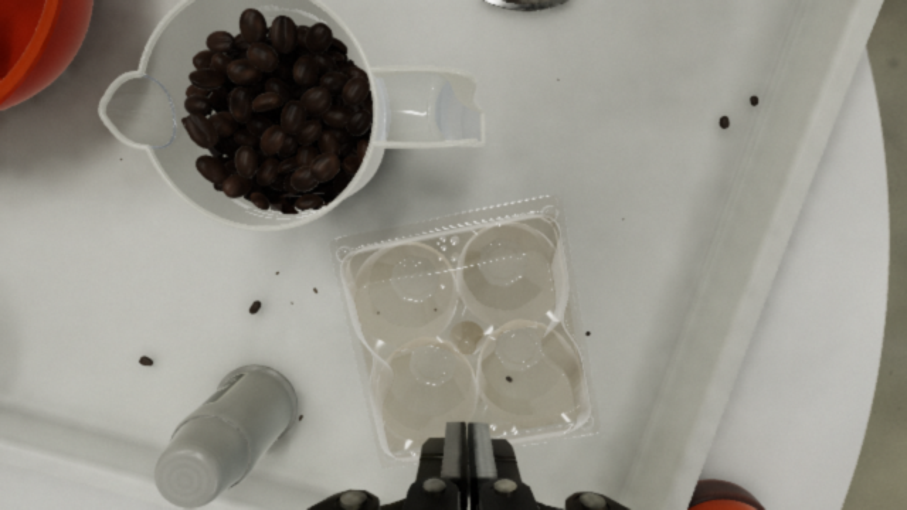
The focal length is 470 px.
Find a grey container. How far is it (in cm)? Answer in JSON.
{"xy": [257, 421], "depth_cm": 22.3}
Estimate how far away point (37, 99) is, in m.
0.243
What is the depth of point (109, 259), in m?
0.254
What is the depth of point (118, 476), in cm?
24.2
